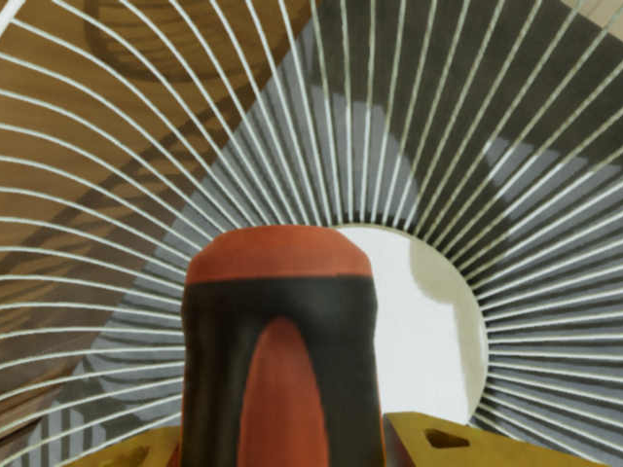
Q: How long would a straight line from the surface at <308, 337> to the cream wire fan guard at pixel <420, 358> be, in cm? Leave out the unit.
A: 10
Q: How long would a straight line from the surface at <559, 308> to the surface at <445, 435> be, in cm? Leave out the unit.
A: 9
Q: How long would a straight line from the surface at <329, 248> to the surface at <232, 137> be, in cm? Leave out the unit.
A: 10
